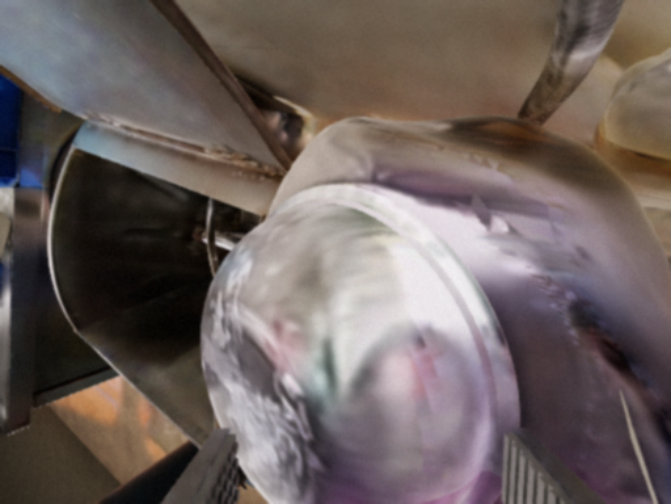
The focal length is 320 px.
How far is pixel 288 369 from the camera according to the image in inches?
4.28

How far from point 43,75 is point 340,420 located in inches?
19.67

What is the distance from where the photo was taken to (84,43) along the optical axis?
25.3 centimetres

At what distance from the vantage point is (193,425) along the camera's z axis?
1.432 feet

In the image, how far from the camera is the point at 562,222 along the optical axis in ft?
0.472

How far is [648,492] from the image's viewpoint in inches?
4.63

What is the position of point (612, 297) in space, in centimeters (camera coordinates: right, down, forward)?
(11.4, 1.9, 13.4)

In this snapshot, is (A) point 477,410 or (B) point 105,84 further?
(B) point 105,84

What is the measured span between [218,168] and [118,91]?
4.50 inches

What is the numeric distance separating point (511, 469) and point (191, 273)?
0.729 metres

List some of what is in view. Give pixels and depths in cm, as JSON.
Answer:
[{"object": "metal mixing shaft", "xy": [202, 235], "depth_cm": 67.0}]

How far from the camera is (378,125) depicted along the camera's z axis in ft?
0.550

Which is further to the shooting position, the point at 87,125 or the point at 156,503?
the point at 156,503

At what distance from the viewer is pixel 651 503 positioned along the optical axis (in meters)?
0.117

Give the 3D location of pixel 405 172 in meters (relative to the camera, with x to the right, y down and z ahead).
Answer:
(0.030, -0.034, 0.138)

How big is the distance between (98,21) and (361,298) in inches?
9.92

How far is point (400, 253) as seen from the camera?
117mm

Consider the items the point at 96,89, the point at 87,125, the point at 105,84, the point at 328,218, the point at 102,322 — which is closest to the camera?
the point at 328,218
